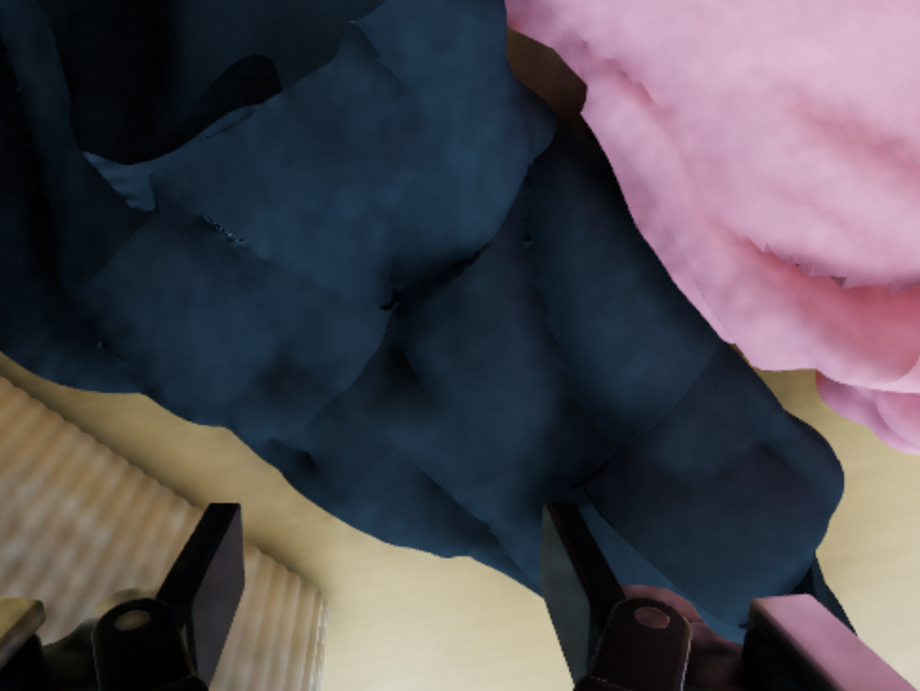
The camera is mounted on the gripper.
### Nearer to the end effector: the point at (619, 338) or the point at (355, 344)? Tell me briefly.
That's the point at (355, 344).

